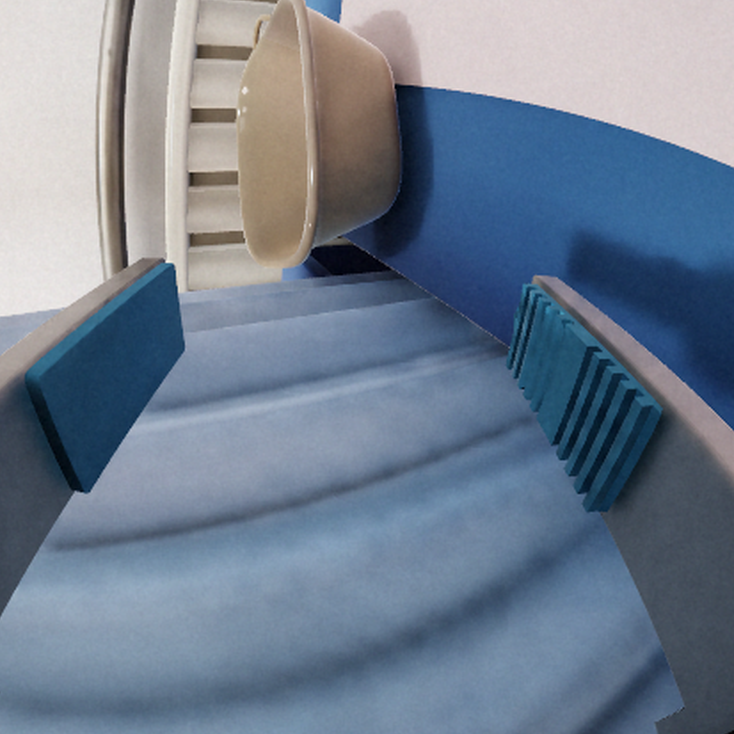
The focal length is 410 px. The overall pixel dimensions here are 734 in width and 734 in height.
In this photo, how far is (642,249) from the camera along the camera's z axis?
13.5 cm

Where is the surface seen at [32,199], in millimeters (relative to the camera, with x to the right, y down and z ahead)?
(-452, -209, 386)

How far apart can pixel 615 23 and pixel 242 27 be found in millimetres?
447

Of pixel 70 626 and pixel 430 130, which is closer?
pixel 70 626

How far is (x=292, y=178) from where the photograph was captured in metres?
0.367

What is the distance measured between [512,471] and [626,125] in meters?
0.147

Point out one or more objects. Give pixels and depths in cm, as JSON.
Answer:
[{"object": "beige plastic basin", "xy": [345, 182], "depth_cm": 22.2}, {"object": "metal pipe", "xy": [109, 130], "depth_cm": 34.6}]

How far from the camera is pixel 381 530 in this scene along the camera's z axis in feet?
0.401

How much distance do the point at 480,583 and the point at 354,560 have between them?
2.21 inches

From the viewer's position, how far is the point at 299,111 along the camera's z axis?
34.3cm

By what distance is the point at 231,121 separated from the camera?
0.424 meters

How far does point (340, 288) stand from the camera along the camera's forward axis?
0.281m

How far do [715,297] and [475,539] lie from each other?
12.2cm

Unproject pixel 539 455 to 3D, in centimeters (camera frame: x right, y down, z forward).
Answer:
(7.2, 3.9, 16.0)

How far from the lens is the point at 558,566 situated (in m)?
0.144

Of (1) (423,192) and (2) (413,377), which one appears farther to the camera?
(1) (423,192)

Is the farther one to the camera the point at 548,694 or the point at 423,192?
the point at 423,192

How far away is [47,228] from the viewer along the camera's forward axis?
418mm
